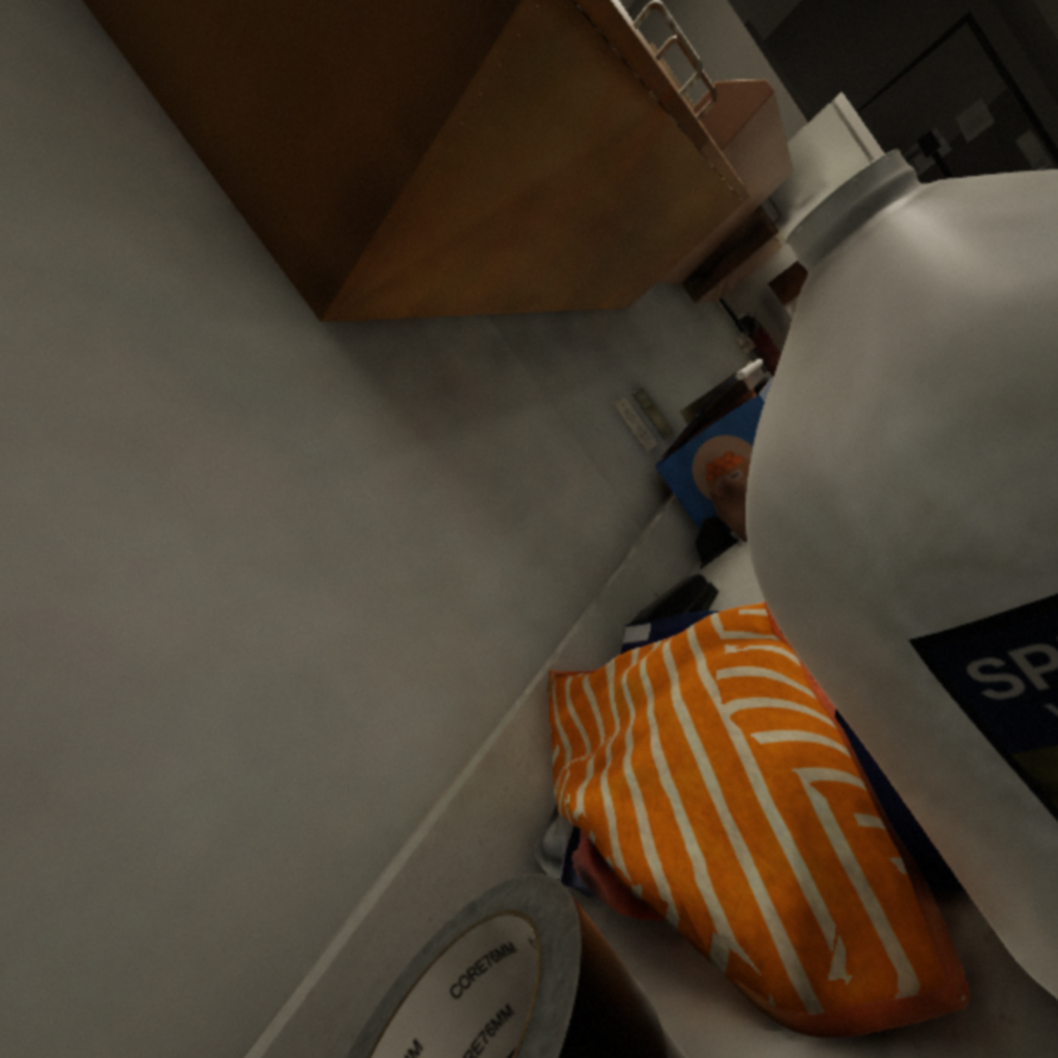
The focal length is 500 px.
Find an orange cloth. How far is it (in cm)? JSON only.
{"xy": [703, 751], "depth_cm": 26.4}
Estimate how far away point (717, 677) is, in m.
0.29
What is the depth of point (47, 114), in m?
0.39
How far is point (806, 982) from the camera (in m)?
0.20
